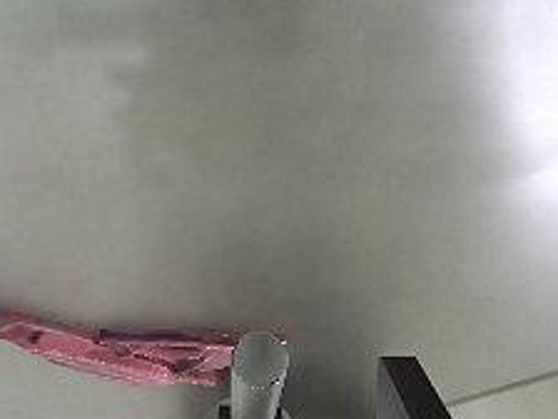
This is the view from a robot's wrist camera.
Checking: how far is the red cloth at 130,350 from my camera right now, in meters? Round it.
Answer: 0.75m.
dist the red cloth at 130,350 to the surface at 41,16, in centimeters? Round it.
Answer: 52cm.
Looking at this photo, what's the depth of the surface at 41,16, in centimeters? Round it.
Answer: 28cm.
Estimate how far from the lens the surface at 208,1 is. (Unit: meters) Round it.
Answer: 0.28m.
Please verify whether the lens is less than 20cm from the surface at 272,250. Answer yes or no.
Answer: No.
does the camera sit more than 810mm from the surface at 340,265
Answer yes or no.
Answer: No.
